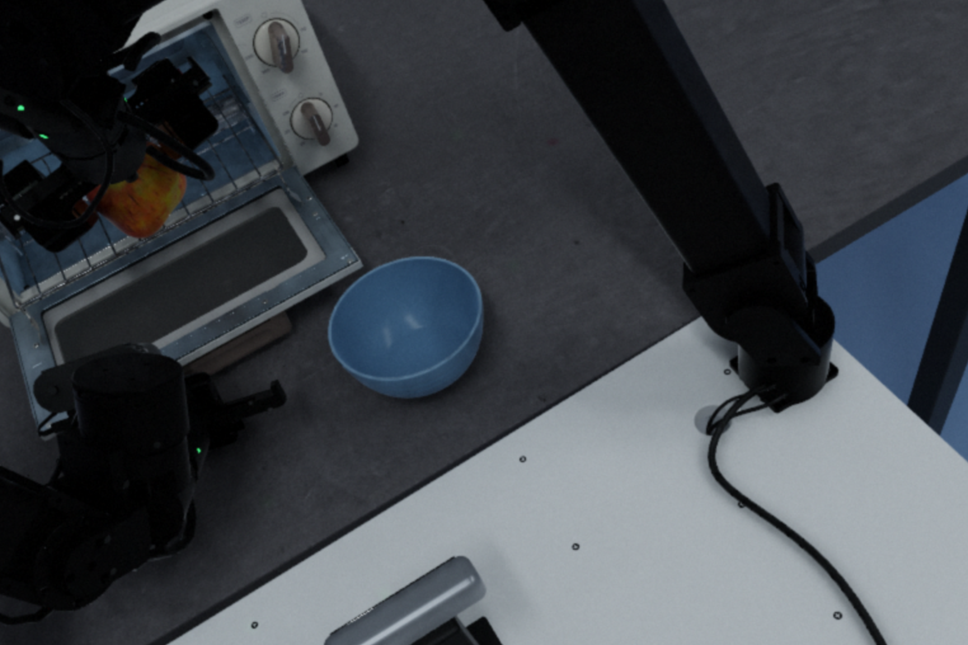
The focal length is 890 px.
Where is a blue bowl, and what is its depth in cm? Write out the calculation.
Pixel: (424, 312)
Opposite edges: (328, 327), (482, 327)
Span in pixels = 482 − 328 = 154 px
Real span ≈ 12.1 cm
Depth = focal length × real span ÷ span in pixels = 890 × 12.1 ÷ 154 = 69.9 cm
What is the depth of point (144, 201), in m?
0.672
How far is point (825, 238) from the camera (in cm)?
69.8
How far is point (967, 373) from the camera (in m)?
1.468
